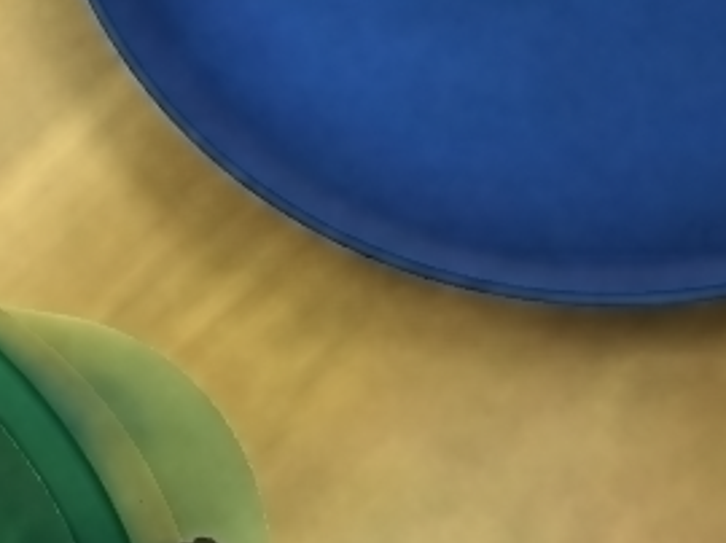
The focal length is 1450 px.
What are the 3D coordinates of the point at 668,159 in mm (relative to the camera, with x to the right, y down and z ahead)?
(48, -18, 236)

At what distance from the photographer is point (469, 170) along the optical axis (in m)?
0.24

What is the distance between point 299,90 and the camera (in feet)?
0.80

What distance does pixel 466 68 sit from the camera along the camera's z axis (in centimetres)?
24.1

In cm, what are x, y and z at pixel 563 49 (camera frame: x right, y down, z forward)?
(3.2, -3.6, 23.9)

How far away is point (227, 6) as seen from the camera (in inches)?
9.74

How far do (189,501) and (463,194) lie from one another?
11.8 cm

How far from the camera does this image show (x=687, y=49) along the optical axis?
0.24 metres

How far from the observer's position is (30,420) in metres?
0.09

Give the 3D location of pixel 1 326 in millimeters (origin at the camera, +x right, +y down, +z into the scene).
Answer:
(-26, 4, 104)

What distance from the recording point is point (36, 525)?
177 mm

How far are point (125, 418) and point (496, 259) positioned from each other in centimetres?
11.4

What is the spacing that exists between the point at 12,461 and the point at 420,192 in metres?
0.09

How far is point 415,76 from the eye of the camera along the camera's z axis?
0.24 meters

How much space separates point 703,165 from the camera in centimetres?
23.5
